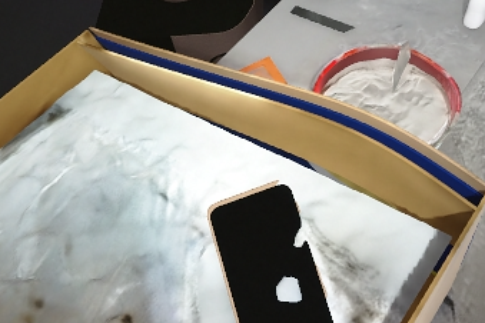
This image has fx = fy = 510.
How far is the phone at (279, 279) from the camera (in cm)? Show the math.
True span ≈ 6.9 cm
Opposite edges: (228, 296), (317, 268)
Span in pixels = √((317 - 228)² + (296 - 268)²) = 93 px
Distance from the camera = focal length × true span / span in pixels = 510 × 6.9 / 93 = 37.8 cm
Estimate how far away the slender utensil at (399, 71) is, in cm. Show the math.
True span ≈ 6.7 cm
Opposite edges: (394, 91), (408, 40)
Span in pixels = √((408 - 394)² + (91 - 40)²) = 53 px
Distance from the camera = focal length × true span / span in pixels = 510 × 6.7 / 53 = 64.5 cm
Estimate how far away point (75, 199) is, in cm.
44.2
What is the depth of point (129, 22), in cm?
158.7
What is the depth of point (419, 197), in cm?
41.2
